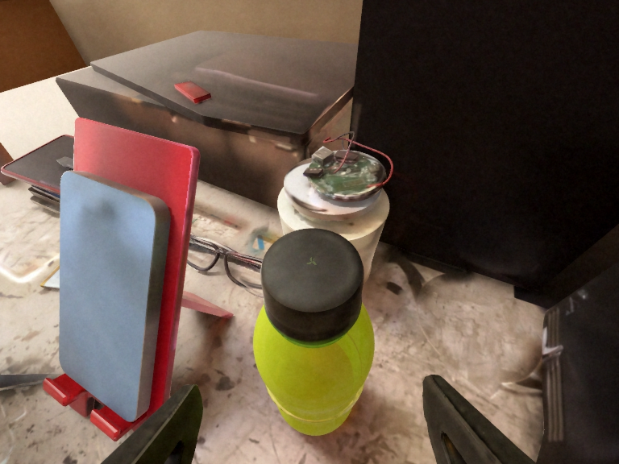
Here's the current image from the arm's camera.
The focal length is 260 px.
Question: relative position of the white disc at pixel 326,212 wrt fingertips in gripper coords
Answer in cm. Answer in a sentence.
Answer: It's 1.3 cm to the right, 2.8 cm up and 11.5 cm forward.

Question: you need to point at the spot at pixel 284,71 - up or down in your camera picture? Tell me briefly.
Answer: Up from the camera's view.

Question: Closer to the jaws, the red-edged phone at pixel 35,170 or is it the red phone stand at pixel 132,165? Tell me briefly.
Answer: The red phone stand is closer.

Question: What translation of the gripper, in its own frame, lands the fingertips on the blue-grey phone at pixel 110,289 in cm? Answer in a sentence.
Answer: 11.1 cm to the left, 0.2 cm up and 5.8 cm forward to get there.

